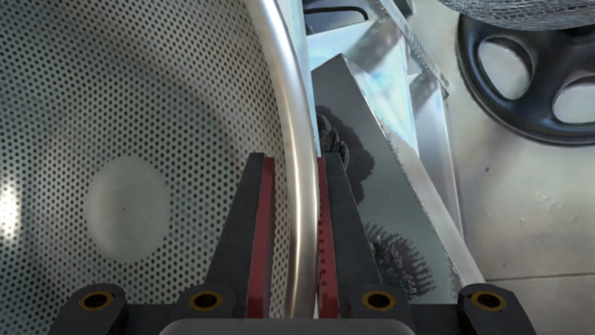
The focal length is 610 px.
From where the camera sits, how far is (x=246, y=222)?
14.3 centimetres

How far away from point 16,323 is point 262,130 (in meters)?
0.17

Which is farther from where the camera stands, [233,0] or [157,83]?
[157,83]

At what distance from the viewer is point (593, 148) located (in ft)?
3.59

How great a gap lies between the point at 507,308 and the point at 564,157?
1.10m

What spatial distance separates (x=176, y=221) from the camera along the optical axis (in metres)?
0.28

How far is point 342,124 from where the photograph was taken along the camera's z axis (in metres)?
0.66

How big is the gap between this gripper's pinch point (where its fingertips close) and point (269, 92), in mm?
63

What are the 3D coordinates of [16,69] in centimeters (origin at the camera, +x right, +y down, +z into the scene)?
(-14.1, -4.9, 30.5)

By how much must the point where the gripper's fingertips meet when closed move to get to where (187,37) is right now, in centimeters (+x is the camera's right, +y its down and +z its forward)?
(-4.7, -6.4, 8.2)

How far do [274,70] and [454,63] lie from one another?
111.3 centimetres

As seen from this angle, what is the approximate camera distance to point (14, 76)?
30.7 cm

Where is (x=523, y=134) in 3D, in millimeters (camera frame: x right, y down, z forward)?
(425, -62, 1141)

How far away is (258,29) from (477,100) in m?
1.09

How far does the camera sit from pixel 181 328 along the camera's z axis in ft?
0.17

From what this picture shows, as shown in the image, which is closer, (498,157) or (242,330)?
(242,330)

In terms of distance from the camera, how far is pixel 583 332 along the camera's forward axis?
107.5 centimetres

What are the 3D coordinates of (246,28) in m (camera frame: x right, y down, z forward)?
(-0.019, -0.053, 0.230)

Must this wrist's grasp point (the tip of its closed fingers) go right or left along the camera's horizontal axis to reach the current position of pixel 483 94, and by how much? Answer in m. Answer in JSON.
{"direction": "right", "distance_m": 0.354}

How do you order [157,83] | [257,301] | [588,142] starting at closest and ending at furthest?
[257,301]
[157,83]
[588,142]

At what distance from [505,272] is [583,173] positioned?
0.747ft

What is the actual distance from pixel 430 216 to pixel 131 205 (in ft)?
1.34

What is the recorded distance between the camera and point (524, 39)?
43.74 inches

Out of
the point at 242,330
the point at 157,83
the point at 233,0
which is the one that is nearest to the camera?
the point at 242,330

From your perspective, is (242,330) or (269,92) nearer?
(242,330)

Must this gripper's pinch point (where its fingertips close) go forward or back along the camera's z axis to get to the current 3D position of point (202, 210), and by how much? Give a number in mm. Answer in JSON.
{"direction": "forward", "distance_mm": 92}

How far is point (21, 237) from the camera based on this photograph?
0.32 metres
